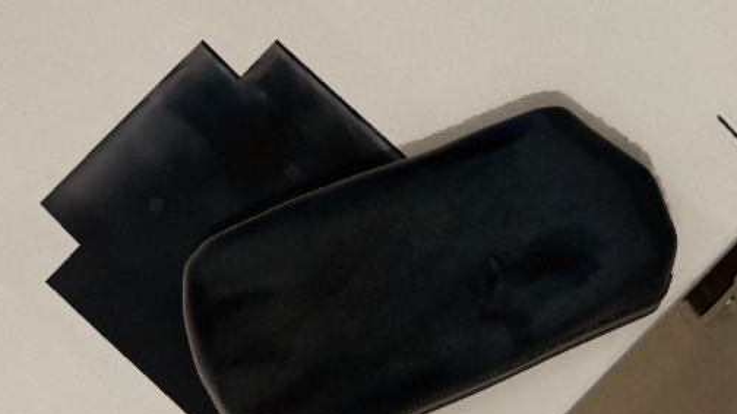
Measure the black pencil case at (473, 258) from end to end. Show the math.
True span ≈ 20.1 cm
Opposite edges: (199, 374), (656, 181)
Apparent span = √((656 − 199)² + (374 − 181)²) = 496 px
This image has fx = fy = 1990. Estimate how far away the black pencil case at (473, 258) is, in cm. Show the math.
Depth = focal length × true span / apparent span = 1990 × 20.1 / 496 = 80.6 cm
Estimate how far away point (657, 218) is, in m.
0.805
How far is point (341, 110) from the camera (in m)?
0.864
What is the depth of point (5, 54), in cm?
86.9
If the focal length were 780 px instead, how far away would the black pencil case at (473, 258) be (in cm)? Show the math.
Depth = focal length × true span / apparent span = 780 × 20.1 / 496 = 31.6 cm
